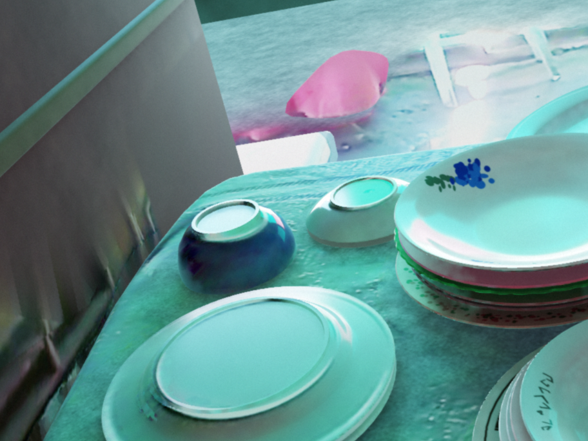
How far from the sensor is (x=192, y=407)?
0.614 metres

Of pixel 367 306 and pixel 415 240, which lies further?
pixel 367 306

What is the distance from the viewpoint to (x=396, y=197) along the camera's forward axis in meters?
0.866

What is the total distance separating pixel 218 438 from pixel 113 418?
109 mm

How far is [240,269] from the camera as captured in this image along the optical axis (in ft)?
2.668

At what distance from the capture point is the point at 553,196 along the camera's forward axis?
0.735 meters

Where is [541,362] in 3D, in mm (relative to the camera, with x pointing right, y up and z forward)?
(162, -93, 534)

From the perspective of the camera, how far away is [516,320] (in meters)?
0.637

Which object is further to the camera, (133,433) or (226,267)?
(226,267)

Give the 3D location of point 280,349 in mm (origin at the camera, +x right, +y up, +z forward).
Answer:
(-11, -104, 658)

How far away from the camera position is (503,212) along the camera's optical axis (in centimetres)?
73.2

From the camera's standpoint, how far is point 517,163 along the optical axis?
0.776 m

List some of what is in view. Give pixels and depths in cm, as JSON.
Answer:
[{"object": "dark blue bowl", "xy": [221, 257], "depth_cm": 81.4}, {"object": "upturned saucer", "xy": [371, 220], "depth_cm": 84.5}]

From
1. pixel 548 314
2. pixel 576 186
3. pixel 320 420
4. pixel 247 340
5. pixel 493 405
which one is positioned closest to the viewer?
pixel 493 405

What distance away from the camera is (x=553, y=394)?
516mm

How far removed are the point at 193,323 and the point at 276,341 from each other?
0.092m

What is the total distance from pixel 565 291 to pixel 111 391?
1.247 feet

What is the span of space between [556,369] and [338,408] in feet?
0.527
